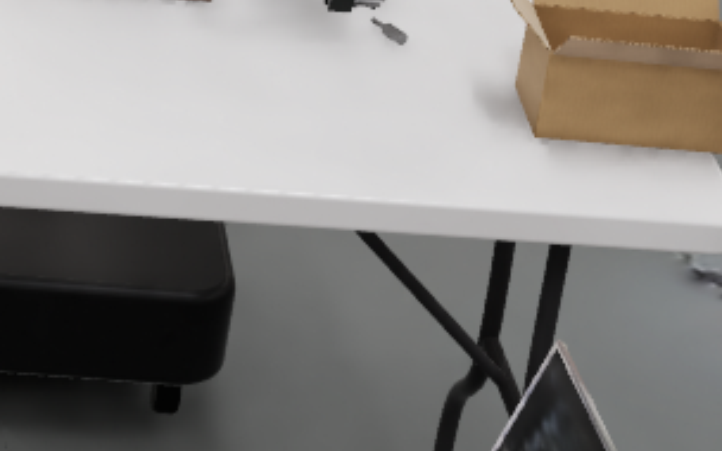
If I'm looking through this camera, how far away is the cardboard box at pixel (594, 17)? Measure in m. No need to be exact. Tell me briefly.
Somewhere near 4.2 metres.
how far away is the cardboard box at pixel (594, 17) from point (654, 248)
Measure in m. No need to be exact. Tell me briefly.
About 0.3 metres.
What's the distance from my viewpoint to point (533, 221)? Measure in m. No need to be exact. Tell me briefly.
4.0 metres.
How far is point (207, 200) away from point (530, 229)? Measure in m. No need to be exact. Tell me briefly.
They're about 0.3 metres apart.
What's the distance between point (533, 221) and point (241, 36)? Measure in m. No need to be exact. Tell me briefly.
approx 0.5 metres
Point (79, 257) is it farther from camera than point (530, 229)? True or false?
true
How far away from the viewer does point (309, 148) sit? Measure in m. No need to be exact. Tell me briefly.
Its depth is about 4.0 metres.
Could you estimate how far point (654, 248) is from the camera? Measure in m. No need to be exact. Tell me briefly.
That's 4.0 metres.
